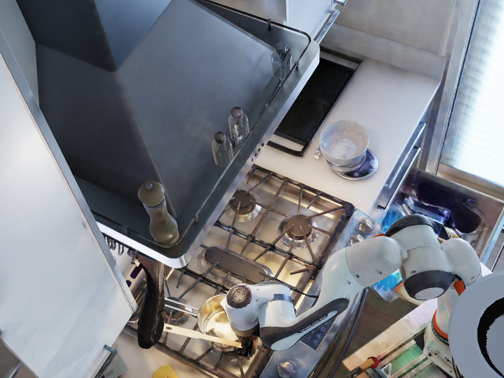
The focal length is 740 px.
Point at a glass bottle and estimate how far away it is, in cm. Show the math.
Position in the image: (282, 70)
Edge pixels: (280, 42), (282, 78)
Size in pixels = √((282 - 280)² + (78 - 42)²) = 36 px
True size ≈ 9.9 cm
Depth = focal length × true size / size in pixels = 740 × 9.9 / 36 = 203.5 cm
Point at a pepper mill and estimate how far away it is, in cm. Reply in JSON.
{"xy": [147, 191], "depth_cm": 157.7}
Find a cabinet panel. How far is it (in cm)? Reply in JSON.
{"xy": [13, 237], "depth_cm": 137.8}
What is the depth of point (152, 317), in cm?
202.6
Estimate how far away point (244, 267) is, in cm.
259.3
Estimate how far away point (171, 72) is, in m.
1.735
